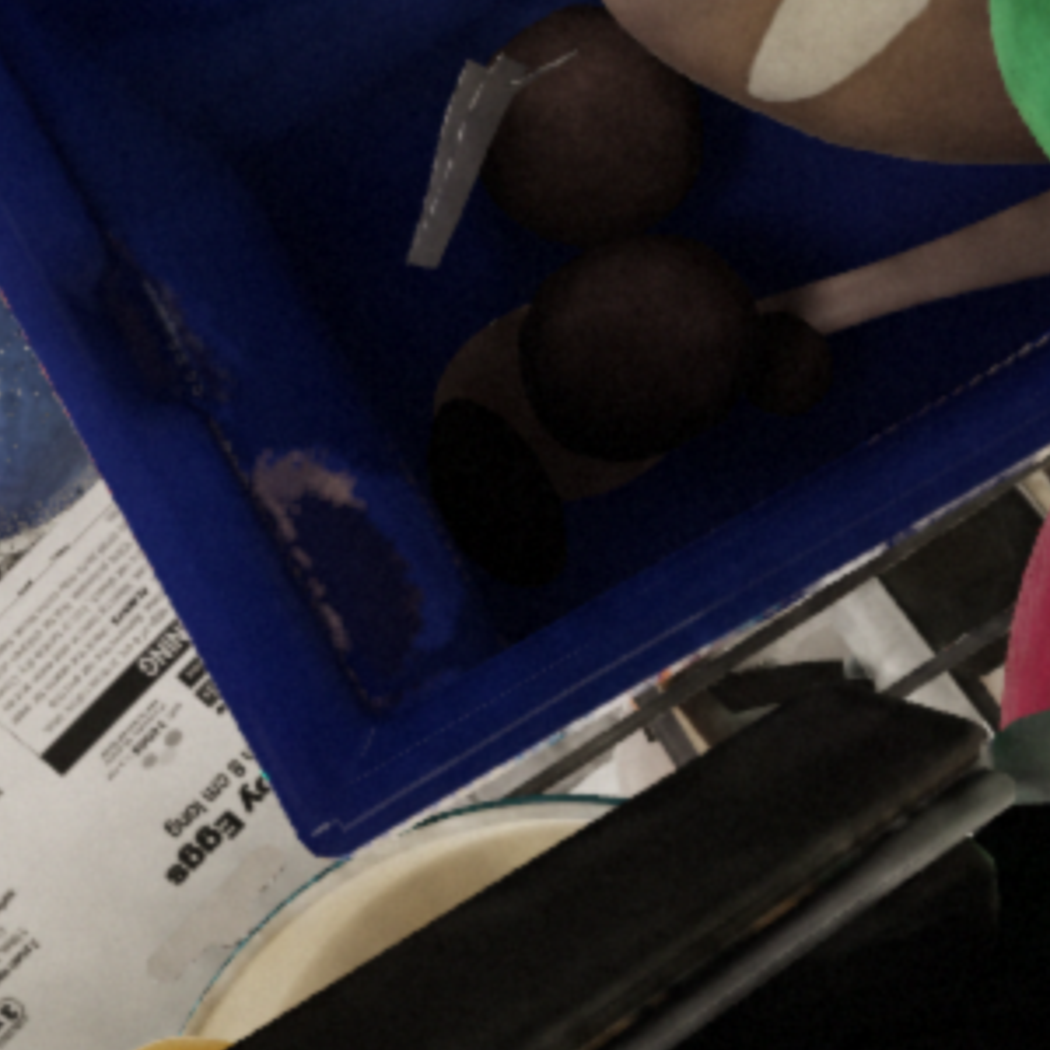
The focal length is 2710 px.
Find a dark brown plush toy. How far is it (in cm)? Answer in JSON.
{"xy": [670, 344], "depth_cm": 41.4}
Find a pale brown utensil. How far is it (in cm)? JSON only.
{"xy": [1037, 232], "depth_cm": 45.2}
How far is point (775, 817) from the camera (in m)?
0.115
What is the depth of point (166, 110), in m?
0.420
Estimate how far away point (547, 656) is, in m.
0.324
